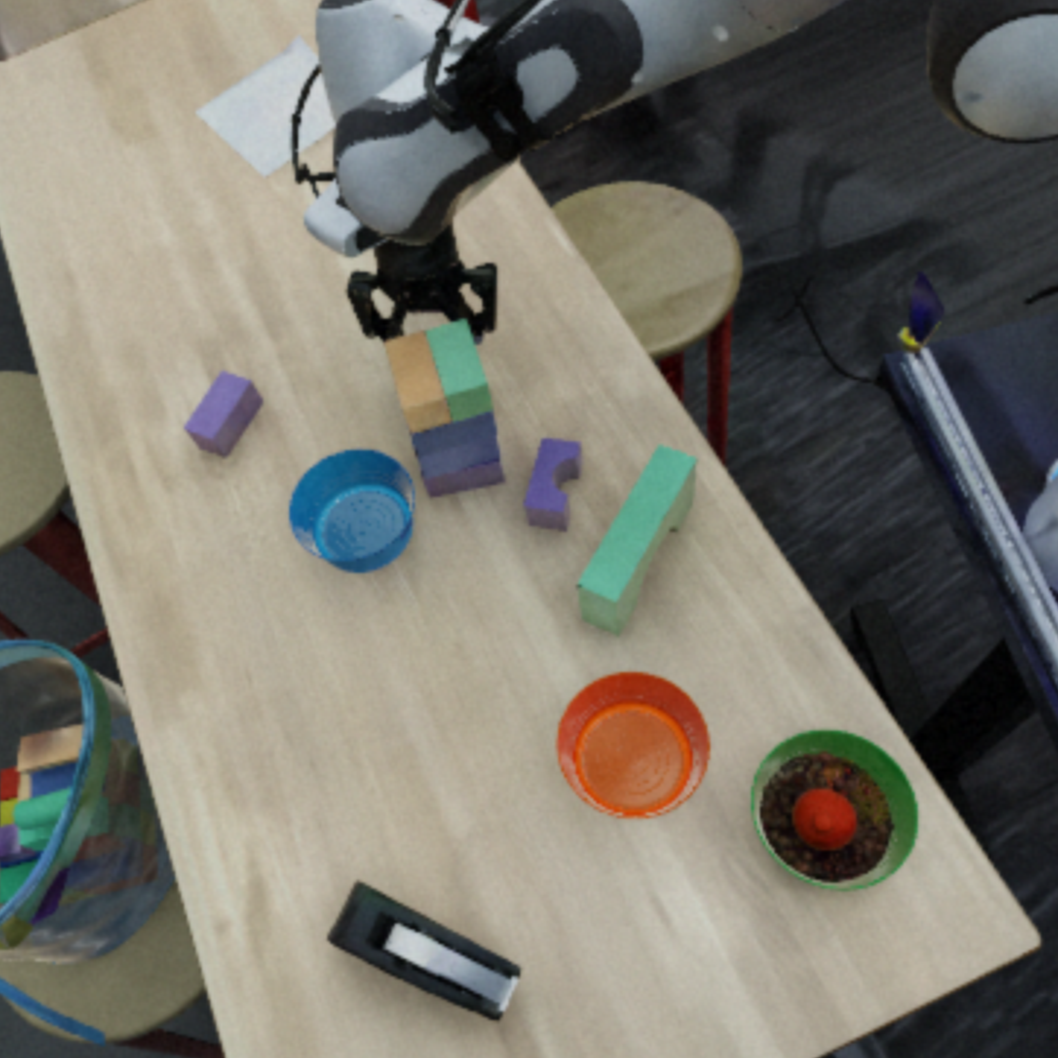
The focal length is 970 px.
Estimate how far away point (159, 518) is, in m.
0.983
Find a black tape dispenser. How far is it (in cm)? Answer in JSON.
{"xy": [489, 974], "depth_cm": 69.4}
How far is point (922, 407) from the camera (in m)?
1.018
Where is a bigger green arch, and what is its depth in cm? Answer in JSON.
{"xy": [661, 483], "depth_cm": 83.0}
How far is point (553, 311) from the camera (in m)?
1.023
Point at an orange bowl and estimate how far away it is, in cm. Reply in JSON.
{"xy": [650, 764], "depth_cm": 80.3}
